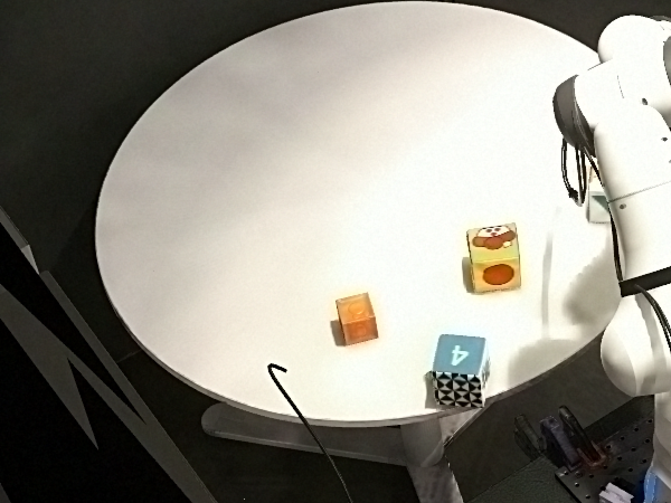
Q1. Would you mind estimating how wide the multicolour cube at (490, 250) is?
[A] 2 cm
[B] 8 cm
[C] 15 cm
[D] 4 cm
A1. B

Q2. Any idea how wide the small orange cube at (364, 320) is?
[A] 3 cm
[B] 6 cm
A2. B

Q3. Work out how far the small orange cube at (364, 320) is from the multicolour cube at (490, 250).
[A] 14 cm
[B] 23 cm
A3. B

